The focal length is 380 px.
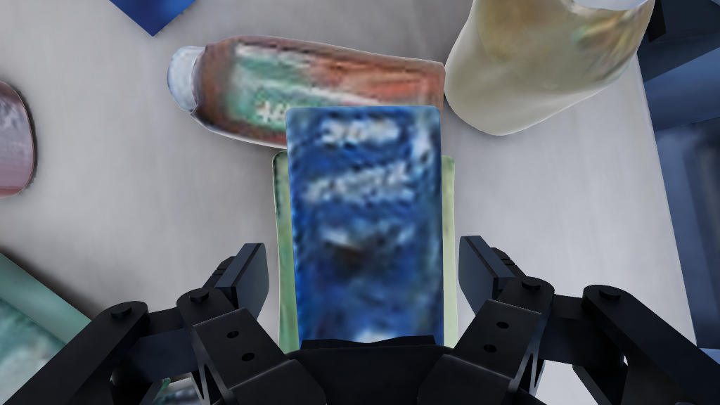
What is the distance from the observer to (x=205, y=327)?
85 millimetres

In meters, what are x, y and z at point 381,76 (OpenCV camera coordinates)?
(0.012, -0.068, 0.209)

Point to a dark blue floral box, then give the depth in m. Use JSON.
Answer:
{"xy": [368, 220], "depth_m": 0.124}

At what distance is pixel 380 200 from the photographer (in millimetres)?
125

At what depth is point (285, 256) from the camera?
0.180 m

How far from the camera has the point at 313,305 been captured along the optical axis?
0.124 metres

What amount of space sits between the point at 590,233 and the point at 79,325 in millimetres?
338

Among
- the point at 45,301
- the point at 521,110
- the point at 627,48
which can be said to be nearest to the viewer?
the point at 627,48

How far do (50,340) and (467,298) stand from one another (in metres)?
0.224

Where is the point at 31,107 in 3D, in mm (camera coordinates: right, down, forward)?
(-230, -67, 268)

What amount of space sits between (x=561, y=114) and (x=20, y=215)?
38.0 cm

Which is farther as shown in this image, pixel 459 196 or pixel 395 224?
pixel 459 196

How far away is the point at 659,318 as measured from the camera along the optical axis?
9.1 cm

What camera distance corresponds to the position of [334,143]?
126 mm

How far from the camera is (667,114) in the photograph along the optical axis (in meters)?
0.618

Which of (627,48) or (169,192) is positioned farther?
(169,192)

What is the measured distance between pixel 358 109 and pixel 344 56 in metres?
0.098

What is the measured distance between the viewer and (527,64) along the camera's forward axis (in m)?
0.163
